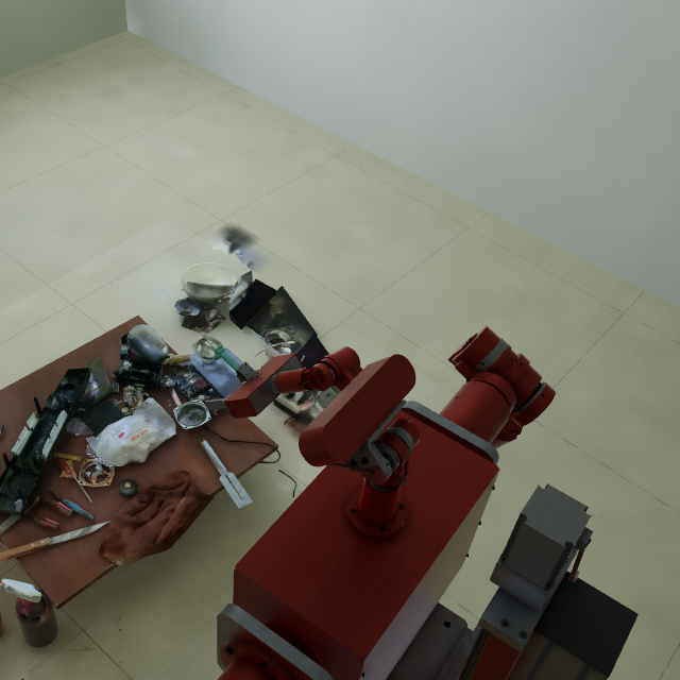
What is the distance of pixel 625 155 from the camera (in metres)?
2.79

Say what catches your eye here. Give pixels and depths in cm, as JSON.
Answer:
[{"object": "cream bowl", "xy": [206, 290], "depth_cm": 276.2}, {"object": "black plastic housing", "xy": [38, 456], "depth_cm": 199.8}, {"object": "brown cloth", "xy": [167, 516], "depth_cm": 193.7}, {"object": "wooden handled knife", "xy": [75, 534], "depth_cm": 189.8}, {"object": "dark green triangular sheet", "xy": [95, 396], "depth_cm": 218.6}]

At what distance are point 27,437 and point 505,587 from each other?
1516mm

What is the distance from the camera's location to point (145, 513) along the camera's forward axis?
193.7cm

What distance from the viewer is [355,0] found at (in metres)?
3.13

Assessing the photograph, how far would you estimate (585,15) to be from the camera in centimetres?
262.5

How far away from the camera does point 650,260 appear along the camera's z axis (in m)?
2.93

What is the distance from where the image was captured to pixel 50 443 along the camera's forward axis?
2034 mm

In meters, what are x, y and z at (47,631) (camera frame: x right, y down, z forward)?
(-0.639, 0.636, 1.836)

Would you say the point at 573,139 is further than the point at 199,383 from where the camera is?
Yes

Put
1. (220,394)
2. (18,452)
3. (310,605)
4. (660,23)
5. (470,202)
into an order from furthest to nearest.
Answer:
(470,202) > (660,23) > (220,394) > (18,452) > (310,605)

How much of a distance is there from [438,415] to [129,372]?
52.65 inches

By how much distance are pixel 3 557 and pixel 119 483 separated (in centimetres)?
29.8

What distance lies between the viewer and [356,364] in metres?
1.61

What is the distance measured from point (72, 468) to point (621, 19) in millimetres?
2047

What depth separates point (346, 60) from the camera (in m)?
3.30

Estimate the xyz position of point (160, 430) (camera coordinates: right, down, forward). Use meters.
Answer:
(-0.445, 0.226, 2.091)

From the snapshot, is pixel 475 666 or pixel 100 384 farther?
pixel 100 384
